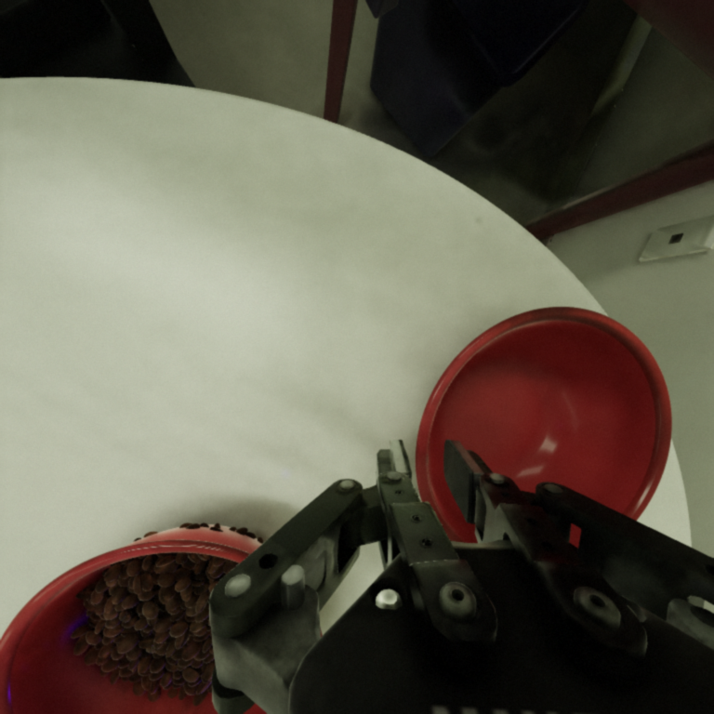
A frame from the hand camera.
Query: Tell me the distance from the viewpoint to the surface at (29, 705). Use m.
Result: 0.157 m
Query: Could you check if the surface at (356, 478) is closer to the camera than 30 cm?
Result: yes
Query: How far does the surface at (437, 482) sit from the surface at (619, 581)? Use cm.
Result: 12.1 cm
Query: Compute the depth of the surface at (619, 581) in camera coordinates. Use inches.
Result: 3.4 in
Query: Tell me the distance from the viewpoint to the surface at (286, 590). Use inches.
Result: 2.7 in
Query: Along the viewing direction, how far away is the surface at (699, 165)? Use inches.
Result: 21.8 in
